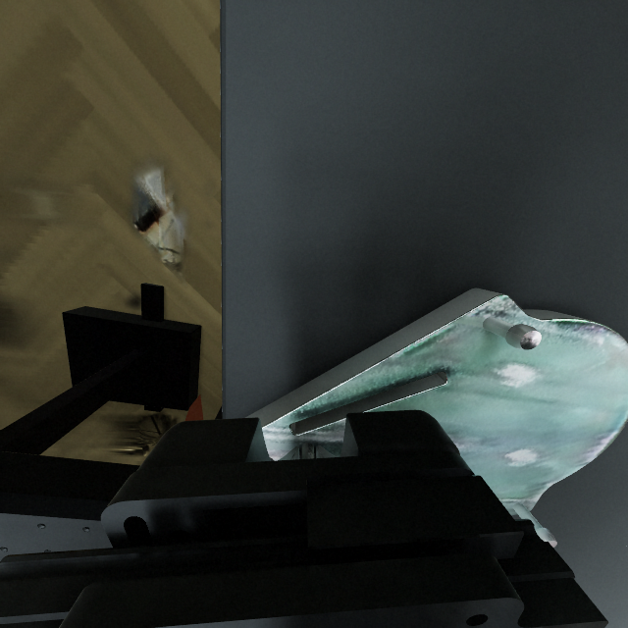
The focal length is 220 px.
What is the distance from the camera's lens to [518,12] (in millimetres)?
98

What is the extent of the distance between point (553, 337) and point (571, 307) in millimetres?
41

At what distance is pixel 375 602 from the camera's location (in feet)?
0.074

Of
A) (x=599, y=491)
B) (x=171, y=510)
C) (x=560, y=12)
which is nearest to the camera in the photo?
(x=171, y=510)

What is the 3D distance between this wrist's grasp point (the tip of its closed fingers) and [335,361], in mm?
62

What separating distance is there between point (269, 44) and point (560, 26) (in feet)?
0.443

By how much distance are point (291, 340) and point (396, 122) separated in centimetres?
13.1

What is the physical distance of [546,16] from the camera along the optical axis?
0.324ft

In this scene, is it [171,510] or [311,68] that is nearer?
[171,510]

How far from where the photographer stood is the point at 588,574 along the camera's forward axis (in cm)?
23.9

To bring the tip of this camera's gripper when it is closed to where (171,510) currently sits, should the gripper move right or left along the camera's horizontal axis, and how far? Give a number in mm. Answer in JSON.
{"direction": "left", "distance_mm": 17}

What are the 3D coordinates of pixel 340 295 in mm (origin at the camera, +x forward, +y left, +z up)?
(134, -16, 11)

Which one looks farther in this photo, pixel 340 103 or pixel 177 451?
pixel 340 103

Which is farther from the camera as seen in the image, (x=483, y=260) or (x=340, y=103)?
(x=483, y=260)

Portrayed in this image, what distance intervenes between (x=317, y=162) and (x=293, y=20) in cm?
5.5

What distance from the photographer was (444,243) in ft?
0.417

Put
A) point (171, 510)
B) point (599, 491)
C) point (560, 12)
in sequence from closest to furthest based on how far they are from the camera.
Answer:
point (171, 510) → point (560, 12) → point (599, 491)

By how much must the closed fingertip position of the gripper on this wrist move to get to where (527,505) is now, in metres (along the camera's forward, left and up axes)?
(0.025, -0.170, -0.058)

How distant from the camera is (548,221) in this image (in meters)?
0.126

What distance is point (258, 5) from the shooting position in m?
0.094

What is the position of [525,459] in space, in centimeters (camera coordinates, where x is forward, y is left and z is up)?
(15.2, -14.9, -10.3)

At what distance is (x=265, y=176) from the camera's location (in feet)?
0.372

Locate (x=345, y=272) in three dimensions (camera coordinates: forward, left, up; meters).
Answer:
(0.130, -0.019, 0.025)

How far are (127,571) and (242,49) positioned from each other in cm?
17.1

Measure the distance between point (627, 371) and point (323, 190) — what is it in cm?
21.5

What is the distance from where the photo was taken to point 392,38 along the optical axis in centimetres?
9.9

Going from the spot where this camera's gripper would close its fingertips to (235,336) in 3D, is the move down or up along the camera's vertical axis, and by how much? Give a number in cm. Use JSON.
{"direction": "up", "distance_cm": 7.7}
